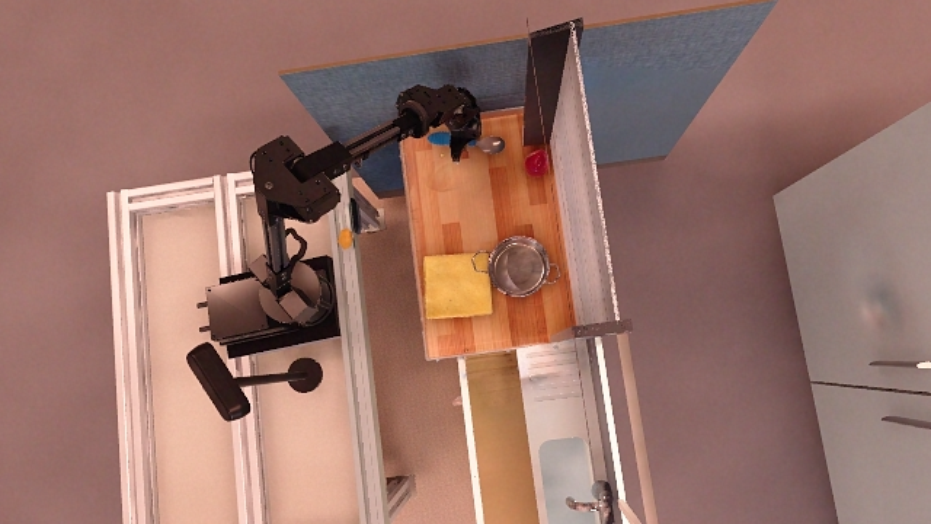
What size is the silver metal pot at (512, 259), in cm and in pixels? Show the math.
Real size: about 10.1 cm
Edges: (490, 278), (546, 253)
Apparent size = sqrt((546 - 490)^2 + (278 - 253)^2) = 61 px
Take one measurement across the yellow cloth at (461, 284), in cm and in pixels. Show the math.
Real size: about 10.7 cm
Edges: (424, 287), (489, 283)
Apparent size = sqrt((489 - 424)^2 + (287 - 283)^2) = 65 px
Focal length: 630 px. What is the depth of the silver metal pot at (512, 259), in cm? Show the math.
Depth = focal length * real size / apparent size = 630 * 10.1 / 61 = 104.3 cm
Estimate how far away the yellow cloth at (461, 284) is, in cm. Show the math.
Depth = focal length * real size / apparent size = 630 * 10.7 / 65 = 103.7 cm
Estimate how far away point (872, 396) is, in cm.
119.0
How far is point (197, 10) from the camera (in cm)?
172.5
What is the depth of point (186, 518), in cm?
107.6
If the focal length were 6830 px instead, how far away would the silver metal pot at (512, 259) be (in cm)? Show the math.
Depth = focal length * real size / apparent size = 6830 * 10.1 / 61 = 1130.9 cm
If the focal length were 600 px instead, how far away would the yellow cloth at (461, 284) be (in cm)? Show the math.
Depth = focal length * real size / apparent size = 600 * 10.7 / 65 = 98.8 cm
